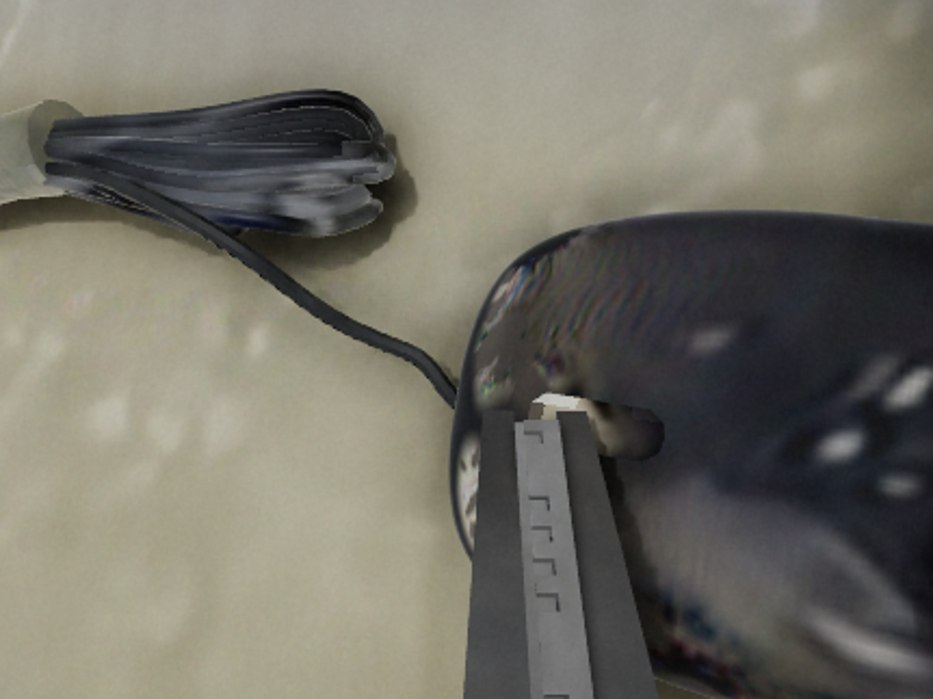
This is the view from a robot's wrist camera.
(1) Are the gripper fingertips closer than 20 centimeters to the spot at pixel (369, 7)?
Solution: Yes.
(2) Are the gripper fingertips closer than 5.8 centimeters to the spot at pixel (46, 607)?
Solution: No.
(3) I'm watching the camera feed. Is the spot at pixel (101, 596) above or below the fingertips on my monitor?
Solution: Below.
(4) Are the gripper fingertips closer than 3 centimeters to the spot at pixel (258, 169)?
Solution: No.
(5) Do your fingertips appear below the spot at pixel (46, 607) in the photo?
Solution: No.
